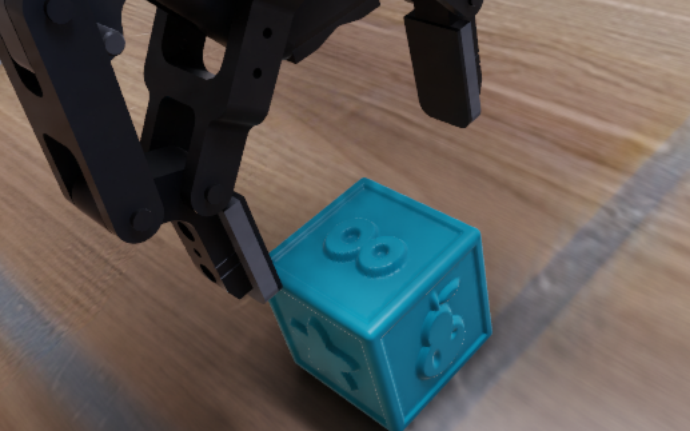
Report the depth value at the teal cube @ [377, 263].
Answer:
approximately 22.8 centimetres
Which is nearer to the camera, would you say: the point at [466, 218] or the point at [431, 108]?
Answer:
the point at [431, 108]
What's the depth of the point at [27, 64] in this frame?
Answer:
approximately 14.5 centimetres
